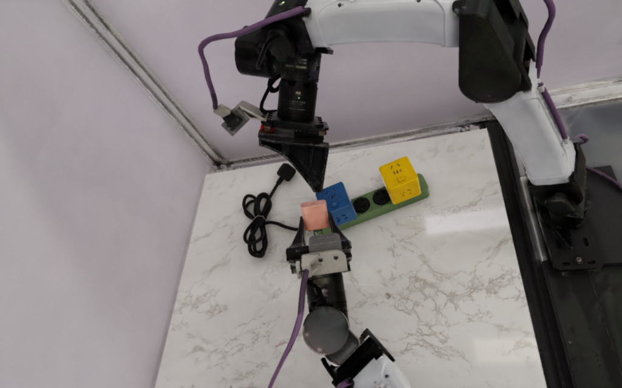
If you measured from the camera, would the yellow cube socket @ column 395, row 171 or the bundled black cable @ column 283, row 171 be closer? The yellow cube socket is closest.
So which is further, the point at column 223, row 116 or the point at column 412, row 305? The point at column 412, row 305 is further.
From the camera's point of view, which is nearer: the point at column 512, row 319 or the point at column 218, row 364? It looks like the point at column 512, row 319 is nearer.
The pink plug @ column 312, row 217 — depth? I'd estimate 64.9cm.
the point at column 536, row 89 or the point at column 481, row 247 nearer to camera Closer: the point at column 536, row 89
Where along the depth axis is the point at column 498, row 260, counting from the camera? 69.7cm, roughly.
